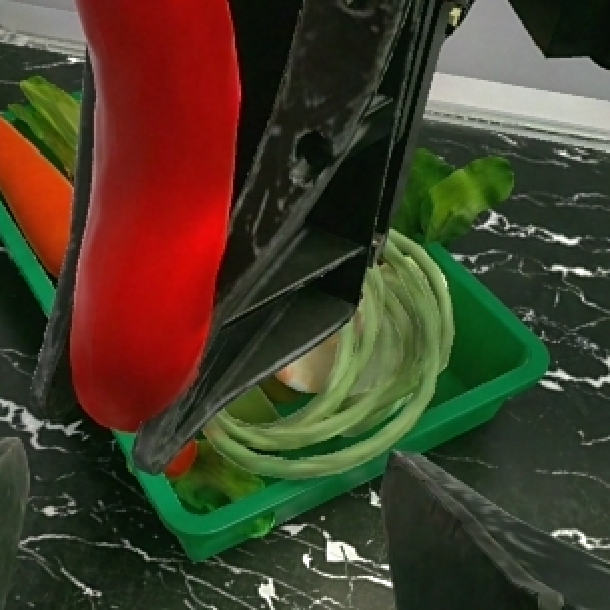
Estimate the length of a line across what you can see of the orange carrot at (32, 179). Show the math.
Actual span ≈ 3.8 cm
Edge pixels: (4, 195), (55, 167)
Apparent span = √((55 - 4)² + (195 - 167)²) = 58 px
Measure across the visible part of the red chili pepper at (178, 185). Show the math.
Actual span ≈ 2.6 cm
Edge pixels: (92, 187), (232, 184)
Apparent span = √((232 - 92)² + (187 - 184)²) = 140 px
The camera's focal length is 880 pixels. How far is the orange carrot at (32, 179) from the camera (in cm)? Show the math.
Depth = focal length · actual span / apparent span = 880 · 3.8 / 58 = 57.7 cm
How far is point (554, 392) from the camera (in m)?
0.571
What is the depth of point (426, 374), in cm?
46.3
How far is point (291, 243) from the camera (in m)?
0.222
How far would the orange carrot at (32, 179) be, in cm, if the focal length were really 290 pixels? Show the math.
Depth = focal length · actual span / apparent span = 290 · 3.8 / 58 = 19.0 cm
